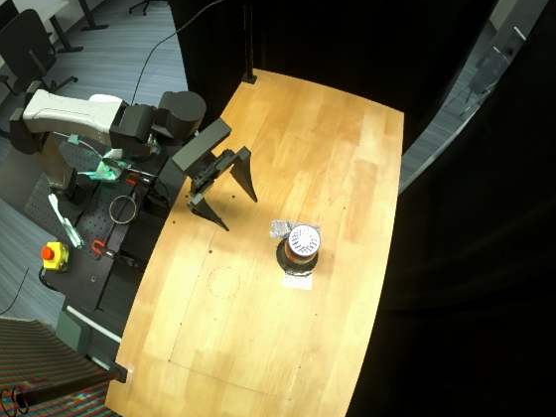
Prompt: Compute the depth of the stop button @ x=62, y=260 in camera coordinates.
a) 10 cm
b) 59 cm
c) 18 cm
d) 32 cm
Response: b

Prompt: Work out how far the spot at x=386, y=356 is from the camera's viewpoint.
a) 65 cm
b) 91 cm
c) 129 cm
Response: b

Prompt: camera-to-spot at x=370, y=143 minus camera-to-spot at x=118, y=380?
a) 30 cm
b) 14 cm
c) 65 cm
Response: a

Prompt: The spot at x=61, y=304 and the spot at x=431, y=62: which one is nearer to the camera?
a) the spot at x=61, y=304
b) the spot at x=431, y=62
Response: b

